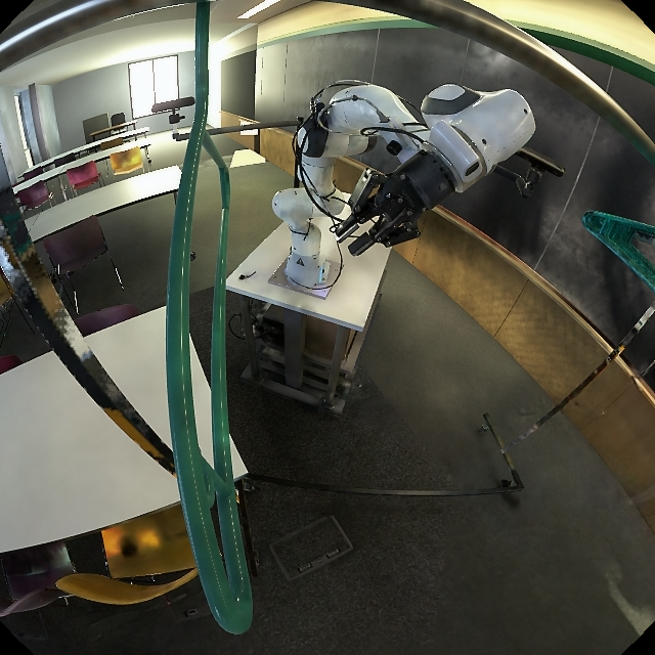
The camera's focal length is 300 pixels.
- distance from camera to the green hanger at <237, 613>?
A. 0.040m B. 0.061m
- B.
- Estimate the distance that separates the green hanger at <237, 613> and the clothes rack at <41, 297>.
A. 0.248m B. 0.118m C. 0.057m
- A.
- If you stretched a string from the spot at pixel <116, 367> straight to the spot at pixel <239, 616>, how long would it be?
A. 2.265m B. 1.074m
- B.
- the depth at the spot at pixel <301, 383>?
A. 1.677m B. 0.952m
- A.
- If I'm looking through this camera, how far away is the clothes rack at <41, 297>?
A. 0.519m B. 0.162m C. 0.290m D. 0.090m
- B.
- Please tell me the depth of the spot at pixel <239, 616> as seen from the camera.
A. 0.029m B. 0.128m C. 0.014m D. 0.061m
- D.
